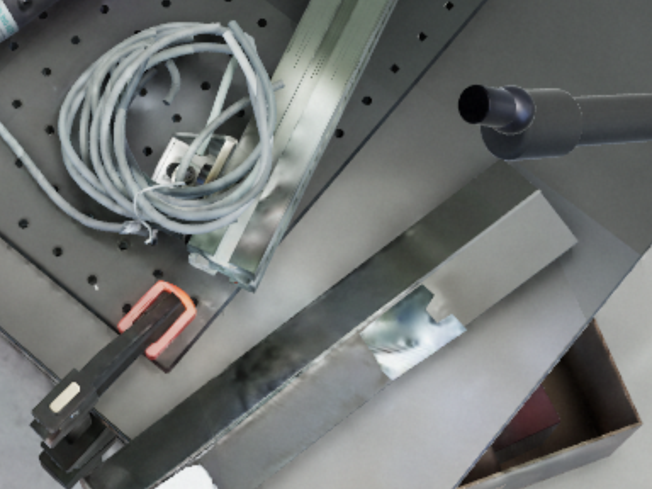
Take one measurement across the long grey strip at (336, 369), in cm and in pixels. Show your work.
True span ~ 6.2 cm
Edges: (294, 314), (363, 404)
Span in pixels = sqrt((363 - 294)**2 + (404 - 314)**2) = 113 px
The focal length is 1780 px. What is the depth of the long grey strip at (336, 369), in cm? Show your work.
Depth = focal length * true span / span in pixels = 1780 * 6.2 / 113 = 97.7 cm
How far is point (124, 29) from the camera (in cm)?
102.3
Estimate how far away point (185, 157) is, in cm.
94.7
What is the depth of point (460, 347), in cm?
96.2
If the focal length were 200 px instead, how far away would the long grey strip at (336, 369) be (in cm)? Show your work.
Depth = focal length * true span / span in pixels = 200 * 6.2 / 113 = 11.0 cm
